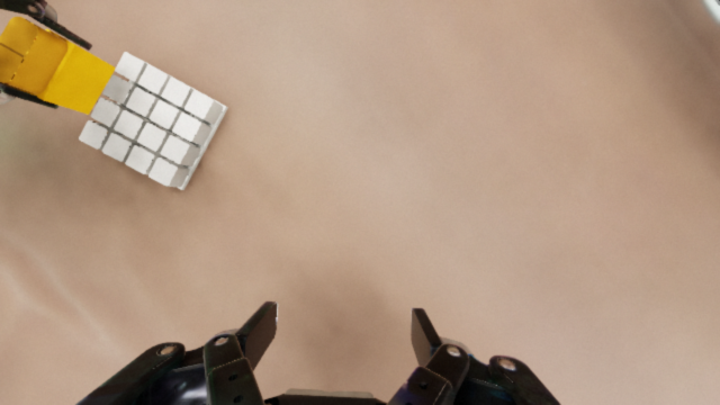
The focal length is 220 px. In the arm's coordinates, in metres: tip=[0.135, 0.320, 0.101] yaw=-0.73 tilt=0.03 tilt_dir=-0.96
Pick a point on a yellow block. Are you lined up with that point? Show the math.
Yellow block: pixel (75, 75)
Where the gripper would land: (352, 253)
Error right in the image ≈ -0.286 m
Error up in the image ≈ 0.195 m
Image right, in the arm's axes = (cos(yaw), sin(yaw)) = (cos(-0.73), sin(-0.73)) = (0.745, -0.667)
Image up, in the arm's axes = (-sin(yaw), cos(yaw)) = (0.667, 0.745)
Move = error right × image right + error up × image up = -0.286 × (0.745, -0.667) + 0.195 × (0.667, 0.745) = (-0.083, 0.336) m
Target = tip + move = (0.135, 0.320) + (-0.083, 0.336) = (0.052, 0.656) m
Distance to move = √((-0.083)² + 0.336²) = 0.346 m
Lined up (within 0.02 m)? 0.346 ≥ 0.02, so no
